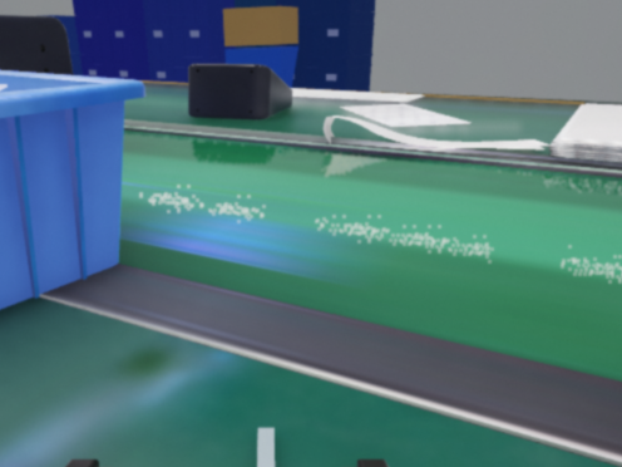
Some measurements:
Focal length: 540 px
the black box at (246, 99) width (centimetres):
6.6
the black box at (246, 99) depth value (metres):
0.687
